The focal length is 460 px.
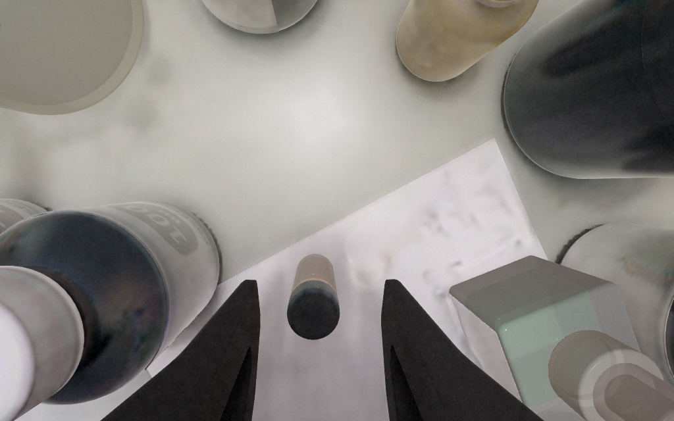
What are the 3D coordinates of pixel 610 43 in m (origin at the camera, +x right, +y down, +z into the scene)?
(0.066, -0.041, 0.112)

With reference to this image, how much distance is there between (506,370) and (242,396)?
8.3cm

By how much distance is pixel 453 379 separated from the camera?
0.225 ft

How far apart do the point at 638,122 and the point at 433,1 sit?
0.193ft

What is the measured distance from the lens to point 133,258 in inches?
4.35

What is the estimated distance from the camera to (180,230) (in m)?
0.146

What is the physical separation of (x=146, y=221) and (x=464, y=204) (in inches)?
4.51

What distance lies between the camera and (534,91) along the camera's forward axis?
5.96 inches

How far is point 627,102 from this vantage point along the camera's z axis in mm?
111

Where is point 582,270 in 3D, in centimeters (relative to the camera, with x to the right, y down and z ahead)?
(8.7, 2.1, 16.5)

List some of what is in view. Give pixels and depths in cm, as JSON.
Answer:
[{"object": "dark cylindrical container", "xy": [550, 83], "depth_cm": 14.1}]

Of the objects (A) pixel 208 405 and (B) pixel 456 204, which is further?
(B) pixel 456 204

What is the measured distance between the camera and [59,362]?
0.285 ft

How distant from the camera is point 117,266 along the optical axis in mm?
107

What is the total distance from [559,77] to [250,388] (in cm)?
12.0

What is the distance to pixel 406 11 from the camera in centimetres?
15.5

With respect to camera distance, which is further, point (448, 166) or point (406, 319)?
point (448, 166)

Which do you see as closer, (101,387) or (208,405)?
(208,405)
